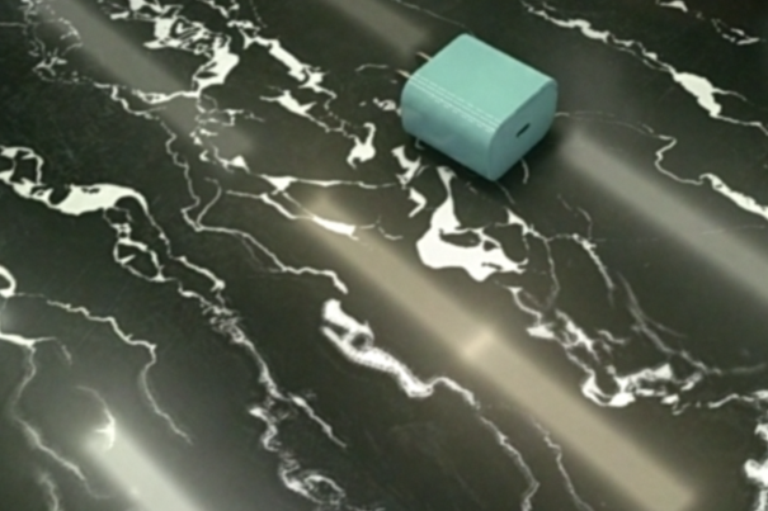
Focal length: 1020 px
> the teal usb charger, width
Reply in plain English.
Maybe 53 mm.
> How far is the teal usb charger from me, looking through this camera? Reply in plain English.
The camera is 368 mm from the teal usb charger.
